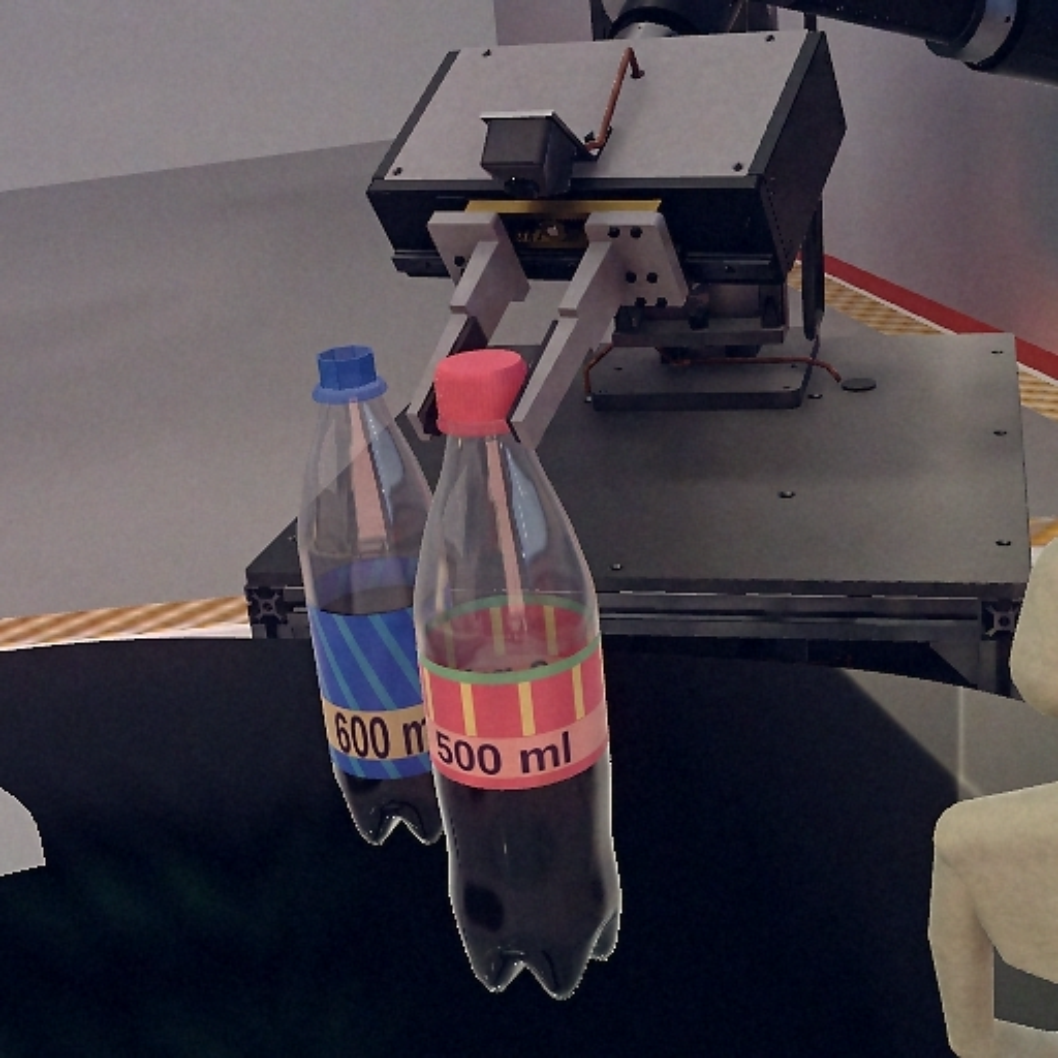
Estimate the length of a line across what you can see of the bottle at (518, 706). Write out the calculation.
Real size ~ 6.2 cm
Opposite edges: (425, 714), (605, 699)
Size in pixels = sqrt((605 - 425)**2 + (714 - 699)**2) = 181 px
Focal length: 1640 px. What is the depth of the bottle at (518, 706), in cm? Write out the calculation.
Distance from the camera = focal length * real size / size in pixels = 1640 * 6.2 / 181 = 56.2 cm
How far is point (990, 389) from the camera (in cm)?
129.7
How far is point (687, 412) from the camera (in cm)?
131.6
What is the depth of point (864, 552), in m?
1.02
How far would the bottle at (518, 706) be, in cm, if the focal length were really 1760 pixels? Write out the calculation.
Distance from the camera = focal length * real size / size in pixels = 1760 * 6.2 / 181 = 60.3 cm
